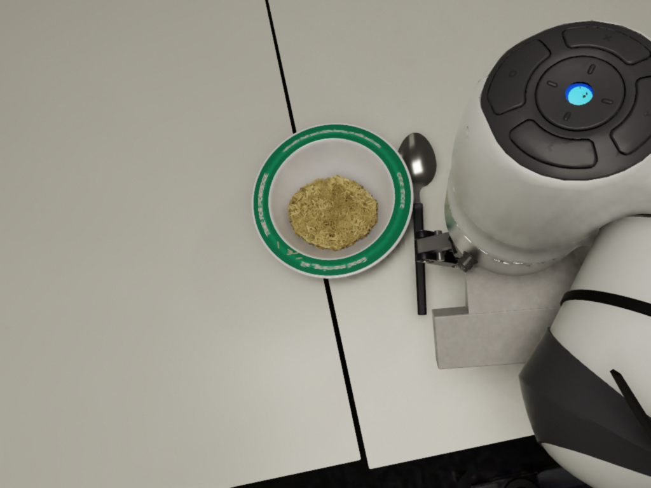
The point at 247,298 has a depth from the camera of 66.1 cm.
The distance from the point at 468,131 to the point at 247,298 is 43.3 cm.
Out of the point at 39,54 and the point at 649,382, the one further from the camera is the point at 39,54.
Looking through the camera, the point at 468,131 is about 26.7 cm away.
The camera is separated from the point at 606,335 by 25.5 cm.
From the viewpoint of this photo, the point at 487,155 is 25.1 cm away.
